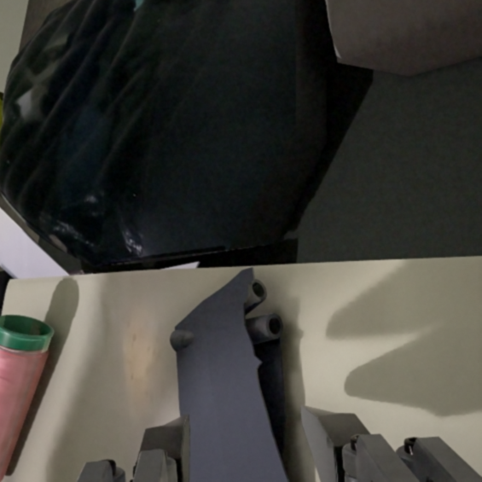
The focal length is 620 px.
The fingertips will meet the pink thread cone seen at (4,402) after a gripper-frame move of 0.14 metres left, 0.04 metres down and 0.17 metres forward.
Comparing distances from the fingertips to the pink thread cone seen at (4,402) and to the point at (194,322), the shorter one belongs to the point at (194,322).
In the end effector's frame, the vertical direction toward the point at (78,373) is down.
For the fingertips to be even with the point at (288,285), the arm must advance 0.04 metres.
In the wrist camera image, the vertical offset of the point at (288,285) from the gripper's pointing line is 0.04 metres up.
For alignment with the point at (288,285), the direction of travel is right.
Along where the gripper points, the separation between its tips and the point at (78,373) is 0.15 metres.
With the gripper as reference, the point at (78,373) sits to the left.
